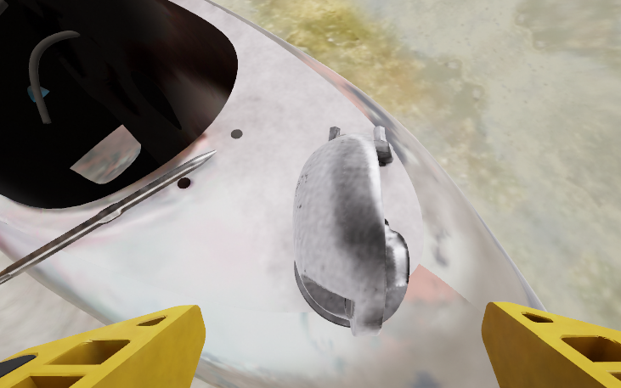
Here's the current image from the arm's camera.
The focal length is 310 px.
### Work out how far the pointed metal rod @ (143,192) is from the camera's viewpoint.
A: 5.5 in
B: 3.9 in
C: 7.8 in
C

### Work out how far the spot at pixel (274,81) is from the camera's viewpoint.
A: 9.6 in
B: 4.2 in
C: 14.5 in
D: 6.4 in
A

### Work out how far the spot at pixel (154,305) is from the camera's viewpoint.
A: 7.0 in
B: 3.3 in
C: 0.8 in
D: 1.6 in
A

